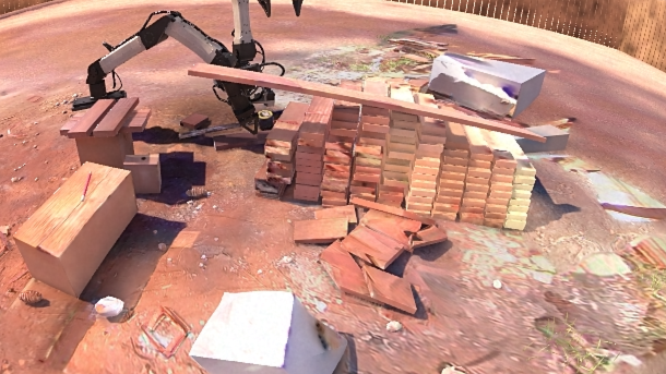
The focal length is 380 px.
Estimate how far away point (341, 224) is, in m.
0.877
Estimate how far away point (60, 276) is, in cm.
56.5
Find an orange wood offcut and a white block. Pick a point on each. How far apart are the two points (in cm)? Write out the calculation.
Orange wood offcut: pixel (335, 227), depth ≈ 87.0 cm
White block: pixel (251, 352), depth ≈ 48.1 cm
Offset in the image plane ≈ 16.0 cm
Depth offset = 87.0 - 48.1 = 38.9 cm
Total distance = √(offset in the image plane² + depth offset²) = √(16.0² + 38.9²) = 42.1 cm
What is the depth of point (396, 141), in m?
0.932
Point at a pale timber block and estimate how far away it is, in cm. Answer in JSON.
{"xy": [50, 243], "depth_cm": 55.4}
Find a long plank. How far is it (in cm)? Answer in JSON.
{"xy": [351, 96], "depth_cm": 86.2}
